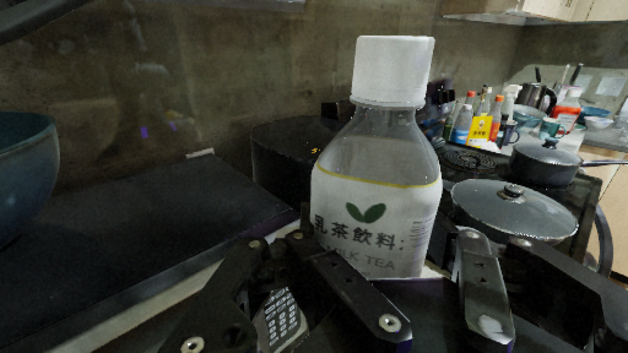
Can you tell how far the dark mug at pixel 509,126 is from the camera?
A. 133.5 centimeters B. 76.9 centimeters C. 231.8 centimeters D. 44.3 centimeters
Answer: A
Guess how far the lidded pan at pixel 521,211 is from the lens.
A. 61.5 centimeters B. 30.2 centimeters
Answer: A
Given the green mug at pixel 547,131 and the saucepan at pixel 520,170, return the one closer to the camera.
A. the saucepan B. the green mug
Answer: A
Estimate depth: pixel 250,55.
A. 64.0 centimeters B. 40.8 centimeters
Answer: A
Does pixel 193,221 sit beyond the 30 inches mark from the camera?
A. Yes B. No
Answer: B
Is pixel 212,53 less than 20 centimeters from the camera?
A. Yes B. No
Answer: B
